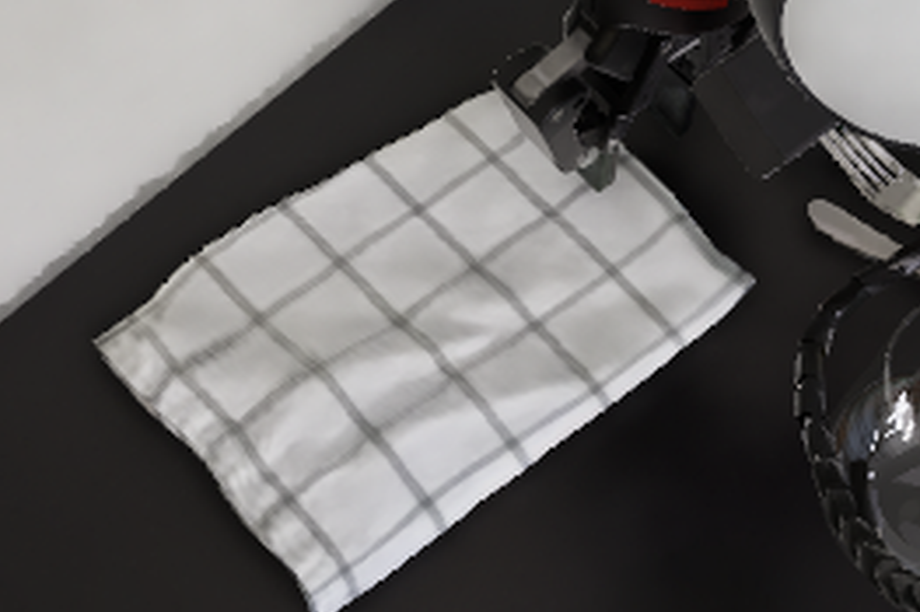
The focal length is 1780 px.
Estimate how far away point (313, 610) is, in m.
0.615
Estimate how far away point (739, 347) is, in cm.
68.7
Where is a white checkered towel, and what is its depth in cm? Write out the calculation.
Position in the image: (494, 333)
Opposite edges: (211, 475), (632, 154)
Apparent span = √((632 - 211)² + (475 - 154)²) = 529 px
True span ≈ 21.1 cm
Depth = focal length · true span / apparent span = 1780 · 21.1 / 529 = 71.0 cm
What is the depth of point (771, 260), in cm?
71.1
